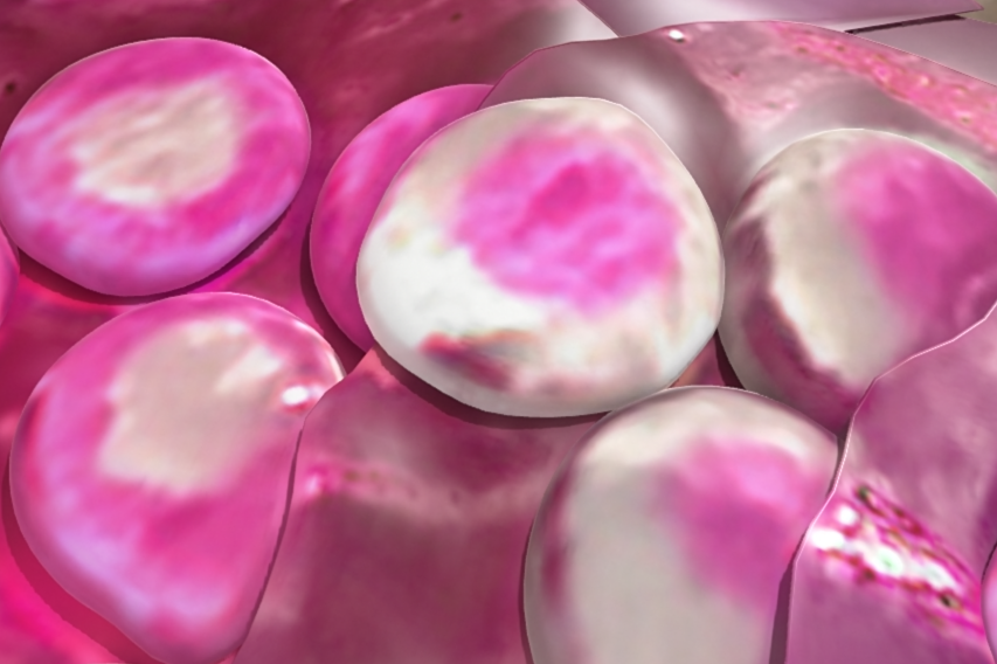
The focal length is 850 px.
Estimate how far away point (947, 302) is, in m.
0.20
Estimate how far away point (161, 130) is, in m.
0.22
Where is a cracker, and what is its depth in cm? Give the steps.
Pixel: (606, 228)
Edges: (359, 257), (723, 257)
Size in the image = 723 - 359 = 364 px
True size ~ 8.4 cm
Depth = focal length * true size / size in the image = 850 * 8.4 / 364 = 19.6 cm
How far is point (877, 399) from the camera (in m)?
0.18
